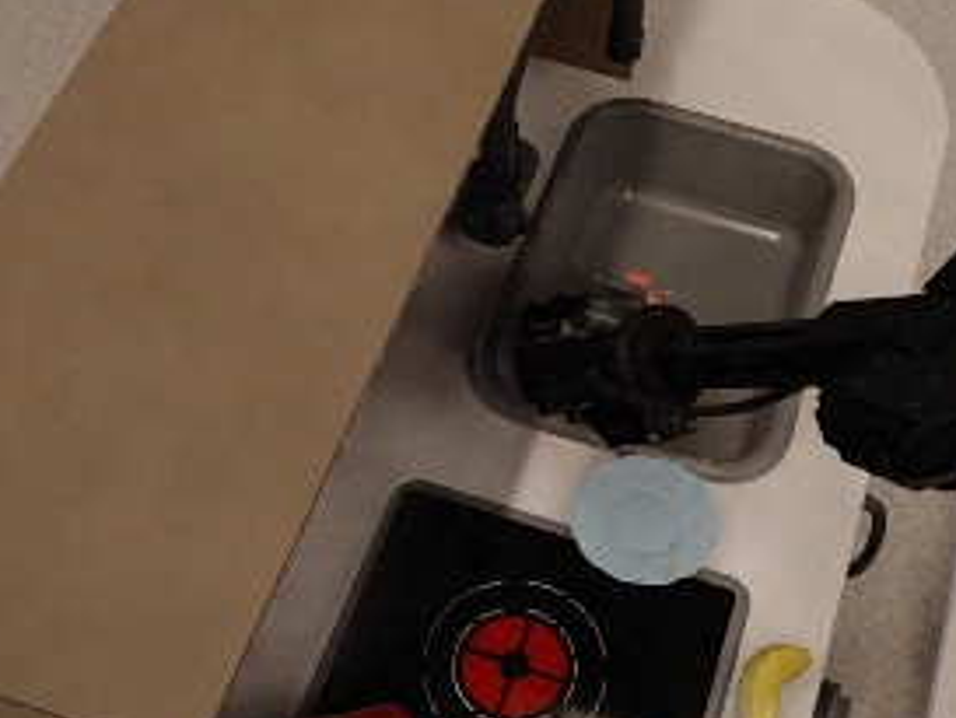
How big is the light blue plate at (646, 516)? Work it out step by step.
Real span ≈ 7.9 cm
Opposite edges: (570, 520), (721, 520)
Span in the image = 721 - 570 = 151 px
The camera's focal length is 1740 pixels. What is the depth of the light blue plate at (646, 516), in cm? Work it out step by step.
Distance from the camera = focal length · real span / span in the image = 1740 · 7.9 / 151 = 91.0 cm
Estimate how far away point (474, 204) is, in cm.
98.9
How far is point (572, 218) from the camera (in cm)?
107.6
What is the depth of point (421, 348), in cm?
97.9
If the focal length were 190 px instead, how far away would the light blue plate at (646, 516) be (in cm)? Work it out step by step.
Distance from the camera = focal length · real span / span in the image = 190 · 7.9 / 151 = 9.9 cm
